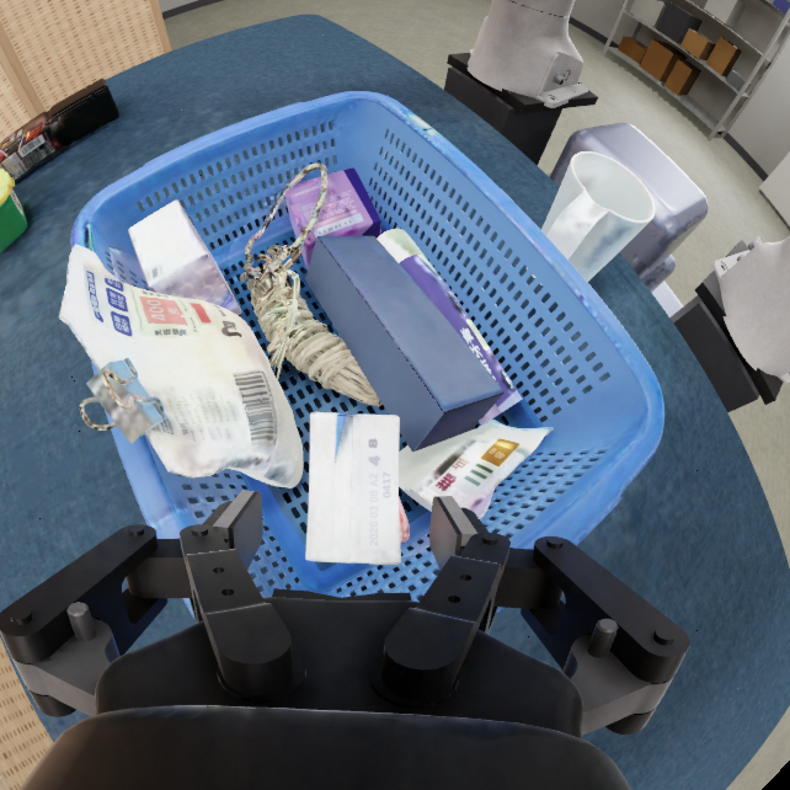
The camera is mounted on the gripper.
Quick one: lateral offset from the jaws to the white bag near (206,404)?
Left by 2.6 inches.
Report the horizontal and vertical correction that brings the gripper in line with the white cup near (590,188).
Right by 8.4 inches, up by 8.4 inches.
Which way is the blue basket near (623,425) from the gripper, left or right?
Right.
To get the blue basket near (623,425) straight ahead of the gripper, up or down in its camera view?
Up.
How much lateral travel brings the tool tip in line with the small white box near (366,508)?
Right by 0.3 inches.
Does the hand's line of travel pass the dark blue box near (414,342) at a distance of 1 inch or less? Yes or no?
No.
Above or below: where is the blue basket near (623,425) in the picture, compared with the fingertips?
Above.
